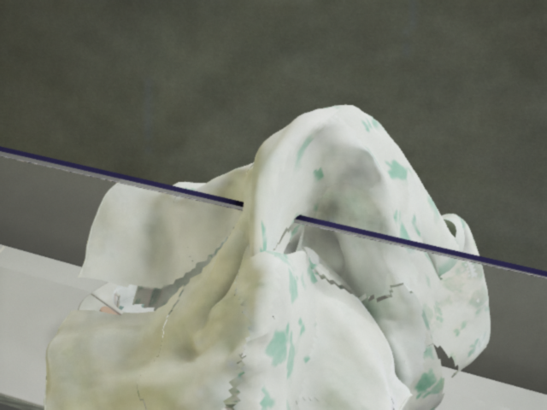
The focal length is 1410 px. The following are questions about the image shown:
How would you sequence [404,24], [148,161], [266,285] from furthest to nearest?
[148,161] → [404,24] → [266,285]

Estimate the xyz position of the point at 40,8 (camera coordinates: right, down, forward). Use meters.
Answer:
(-0.169, -0.142, 1.017)

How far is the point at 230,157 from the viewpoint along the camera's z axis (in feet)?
3.419

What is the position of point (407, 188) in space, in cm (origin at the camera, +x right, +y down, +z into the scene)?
(5.4, -0.7, 56.6)

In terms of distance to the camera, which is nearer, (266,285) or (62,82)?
(266,285)

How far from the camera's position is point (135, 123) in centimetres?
105.2

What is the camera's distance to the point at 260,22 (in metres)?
0.962

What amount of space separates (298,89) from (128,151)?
160mm

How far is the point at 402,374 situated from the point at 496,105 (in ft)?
1.341

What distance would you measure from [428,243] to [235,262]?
0.084m

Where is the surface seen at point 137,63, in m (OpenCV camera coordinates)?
(-0.099, -0.102, 1.018)

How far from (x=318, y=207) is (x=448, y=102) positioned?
404 mm

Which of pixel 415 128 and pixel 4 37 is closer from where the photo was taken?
pixel 415 128

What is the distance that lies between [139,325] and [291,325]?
0.092 meters

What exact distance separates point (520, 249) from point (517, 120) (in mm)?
110

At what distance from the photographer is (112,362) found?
1.899 feet

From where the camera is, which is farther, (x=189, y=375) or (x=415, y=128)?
(x=415, y=128)

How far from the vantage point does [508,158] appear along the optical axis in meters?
0.962

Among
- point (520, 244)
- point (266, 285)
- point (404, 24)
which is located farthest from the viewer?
point (520, 244)

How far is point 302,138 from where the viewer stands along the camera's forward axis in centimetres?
52.9

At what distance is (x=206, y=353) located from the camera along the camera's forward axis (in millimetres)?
531

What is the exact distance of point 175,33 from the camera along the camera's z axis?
0.991 metres

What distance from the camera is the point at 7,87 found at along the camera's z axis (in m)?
1.073
